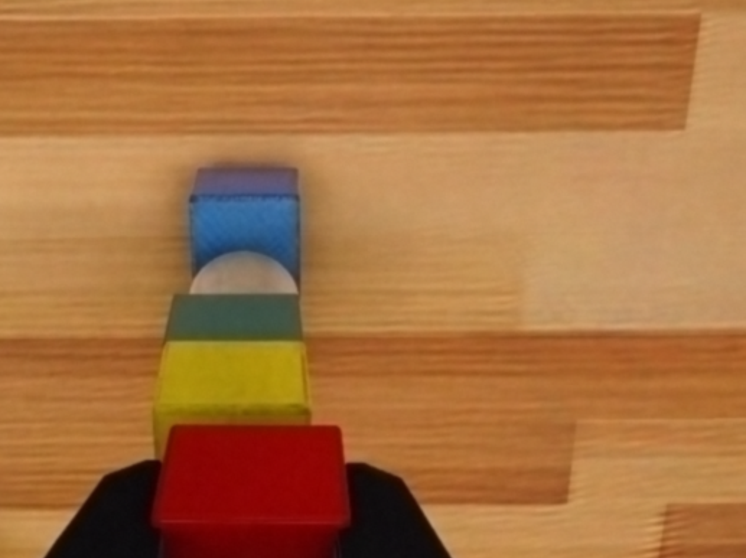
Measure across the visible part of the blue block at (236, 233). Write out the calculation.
Actual size: about 2.8 cm
Edge pixels: (190, 233), (300, 233)
Size in pixels = 300 - 190 = 110 px
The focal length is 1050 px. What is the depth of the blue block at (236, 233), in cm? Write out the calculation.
Distance = focal length * actual size / size in pixels = 1050 * 2.8 / 110 = 26.7 cm
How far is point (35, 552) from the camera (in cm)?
34.0
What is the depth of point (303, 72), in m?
0.28
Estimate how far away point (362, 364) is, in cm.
31.5
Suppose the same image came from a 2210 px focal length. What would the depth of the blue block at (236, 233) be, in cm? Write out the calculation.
Distance = focal length * actual size / size in pixels = 2210 * 2.8 / 110 = 56.3 cm
